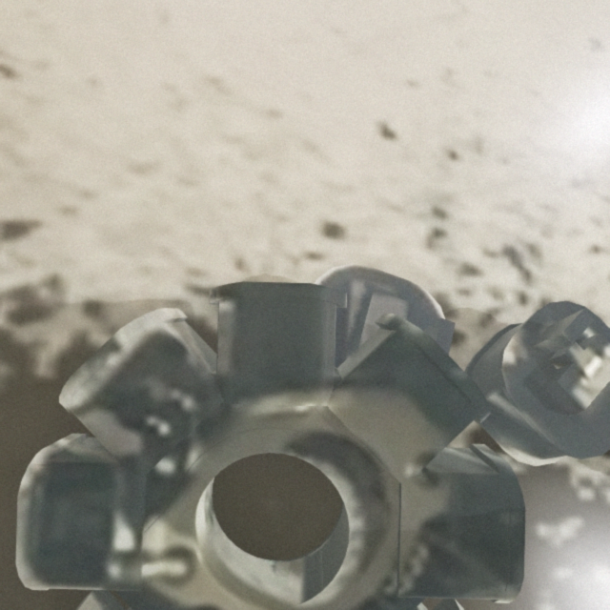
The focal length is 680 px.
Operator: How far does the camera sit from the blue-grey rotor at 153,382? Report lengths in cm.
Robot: Roughly 10.5 centimetres from the viewpoint.
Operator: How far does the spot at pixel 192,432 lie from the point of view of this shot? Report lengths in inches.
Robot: Close to 4.2 inches.
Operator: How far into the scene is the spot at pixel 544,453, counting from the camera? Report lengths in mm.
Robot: That's 150 millimetres.
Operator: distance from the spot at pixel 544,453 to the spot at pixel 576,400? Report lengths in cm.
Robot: It's about 1.8 centimetres.
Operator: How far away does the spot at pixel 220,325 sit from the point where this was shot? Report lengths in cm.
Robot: Somewhere near 10.6 centimetres.
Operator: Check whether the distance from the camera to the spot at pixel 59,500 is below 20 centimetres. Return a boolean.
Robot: true
